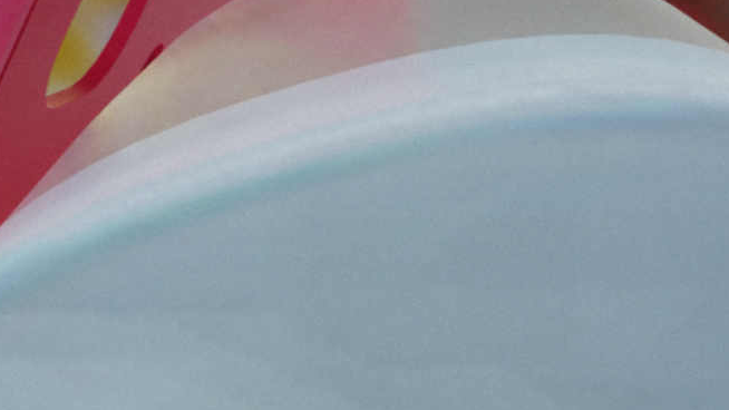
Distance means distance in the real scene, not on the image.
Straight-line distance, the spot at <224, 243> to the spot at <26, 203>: 2 cm.
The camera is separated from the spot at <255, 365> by 6 cm.
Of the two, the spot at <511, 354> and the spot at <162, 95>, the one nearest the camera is the spot at <511, 354>.
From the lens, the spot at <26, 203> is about 8 cm away.
